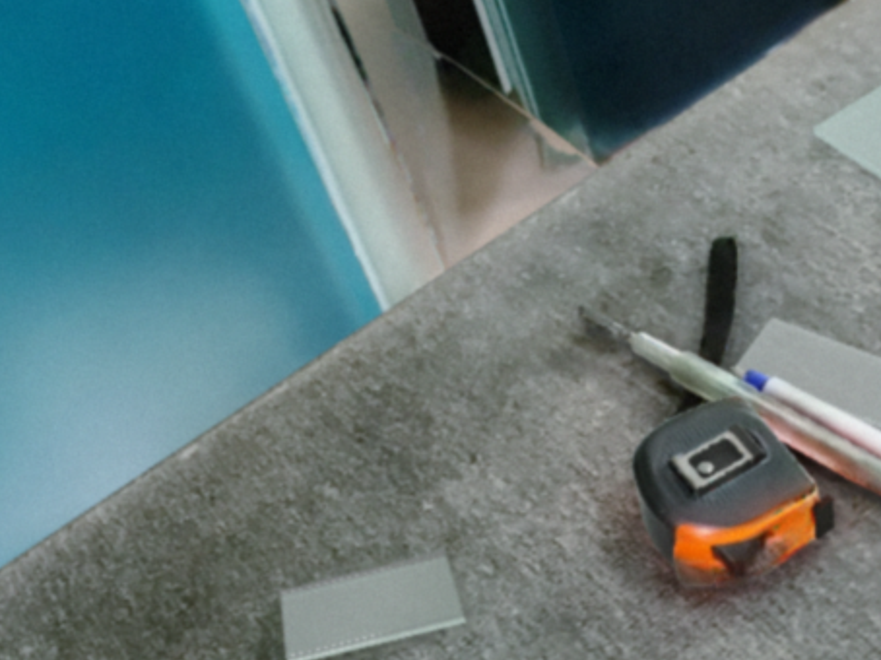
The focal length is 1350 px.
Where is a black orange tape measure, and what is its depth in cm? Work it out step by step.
Pixel: (728, 517)
Opposite edges: (657, 427), (779, 566)
Size in the image = sqrt((779 - 657)^2 + (566 - 427)^2) = 185 px
True size: about 7.0 cm
Depth = focal length * true size / size in the image = 1350 * 7.0 / 185 = 51.1 cm
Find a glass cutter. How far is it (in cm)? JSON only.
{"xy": [854, 466], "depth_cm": 52.7}
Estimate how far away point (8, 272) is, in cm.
140.0
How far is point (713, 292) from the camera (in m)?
0.614
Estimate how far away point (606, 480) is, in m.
0.565
